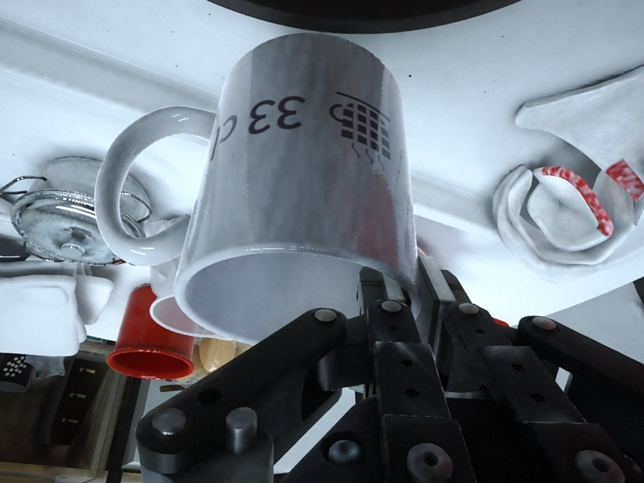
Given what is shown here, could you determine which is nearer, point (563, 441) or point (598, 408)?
point (563, 441)

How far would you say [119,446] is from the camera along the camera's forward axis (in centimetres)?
104.3

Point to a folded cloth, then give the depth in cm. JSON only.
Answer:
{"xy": [24, 336], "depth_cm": 44.7}

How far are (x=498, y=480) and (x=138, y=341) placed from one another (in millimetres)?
443

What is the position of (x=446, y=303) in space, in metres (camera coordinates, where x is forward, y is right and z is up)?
(0.131, 0.037, -0.018)

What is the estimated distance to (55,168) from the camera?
33.2 centimetres

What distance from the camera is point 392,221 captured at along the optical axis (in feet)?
0.444

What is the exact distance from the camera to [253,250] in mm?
119

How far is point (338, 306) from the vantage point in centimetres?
18.9

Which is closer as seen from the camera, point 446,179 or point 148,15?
point 148,15

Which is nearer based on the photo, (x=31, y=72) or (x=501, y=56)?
(x=31, y=72)

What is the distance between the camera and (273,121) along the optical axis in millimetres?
144

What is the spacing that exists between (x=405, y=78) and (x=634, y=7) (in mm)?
128

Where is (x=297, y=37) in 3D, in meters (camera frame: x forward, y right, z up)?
(0.167, -0.009, 0.076)

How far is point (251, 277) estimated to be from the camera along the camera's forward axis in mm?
191

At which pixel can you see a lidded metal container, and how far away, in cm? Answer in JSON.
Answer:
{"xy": [78, 168], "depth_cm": 33.2}

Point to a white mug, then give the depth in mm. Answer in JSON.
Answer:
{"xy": [327, 123], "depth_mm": 143}

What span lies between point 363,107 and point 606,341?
946mm

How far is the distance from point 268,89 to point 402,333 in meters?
0.094

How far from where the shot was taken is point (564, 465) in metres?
0.069
